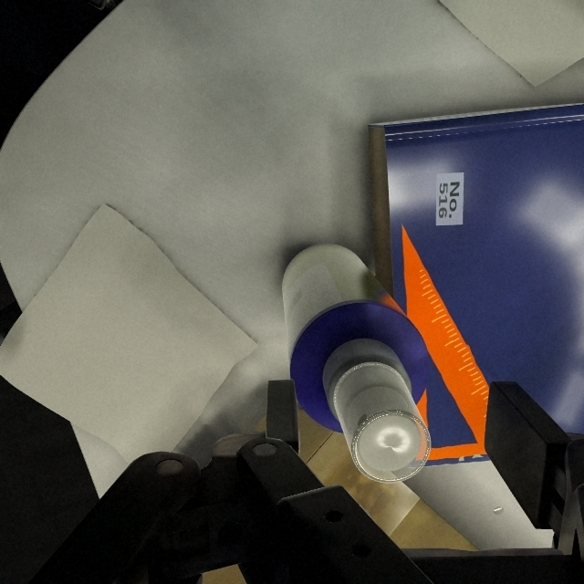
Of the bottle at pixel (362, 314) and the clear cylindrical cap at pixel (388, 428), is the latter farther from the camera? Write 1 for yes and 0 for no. 0
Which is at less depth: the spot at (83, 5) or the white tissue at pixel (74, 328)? The white tissue at pixel (74, 328) sits closer.
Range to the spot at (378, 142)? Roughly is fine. The spot at (378, 142) sits about 31cm away.
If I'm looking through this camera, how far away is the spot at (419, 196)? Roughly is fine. Approximately 30cm.
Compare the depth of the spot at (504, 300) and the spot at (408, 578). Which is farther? I think the spot at (504, 300).
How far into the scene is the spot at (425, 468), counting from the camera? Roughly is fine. About 38cm from the camera.
